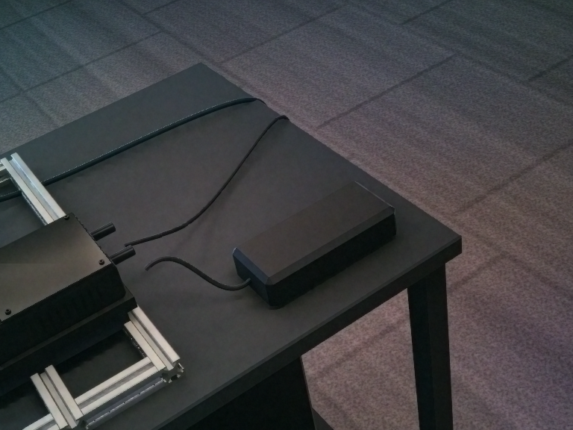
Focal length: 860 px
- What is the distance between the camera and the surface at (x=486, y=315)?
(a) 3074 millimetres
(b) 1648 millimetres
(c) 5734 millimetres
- (b)
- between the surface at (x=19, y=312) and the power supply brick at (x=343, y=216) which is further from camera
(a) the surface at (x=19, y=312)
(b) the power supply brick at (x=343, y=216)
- (b)
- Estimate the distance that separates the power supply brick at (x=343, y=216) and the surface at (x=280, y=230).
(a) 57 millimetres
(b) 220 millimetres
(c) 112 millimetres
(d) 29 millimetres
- (a)
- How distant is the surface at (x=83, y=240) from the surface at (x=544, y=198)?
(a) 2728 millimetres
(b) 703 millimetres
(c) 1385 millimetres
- (c)
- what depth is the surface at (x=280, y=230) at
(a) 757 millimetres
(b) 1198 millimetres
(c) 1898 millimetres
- (a)
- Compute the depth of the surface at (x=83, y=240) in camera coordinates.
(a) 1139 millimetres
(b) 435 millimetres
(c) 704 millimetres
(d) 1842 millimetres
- (c)
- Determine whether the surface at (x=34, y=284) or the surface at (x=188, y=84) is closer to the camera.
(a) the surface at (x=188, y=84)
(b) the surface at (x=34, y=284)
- (b)
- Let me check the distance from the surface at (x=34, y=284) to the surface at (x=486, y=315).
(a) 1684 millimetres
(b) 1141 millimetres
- (b)
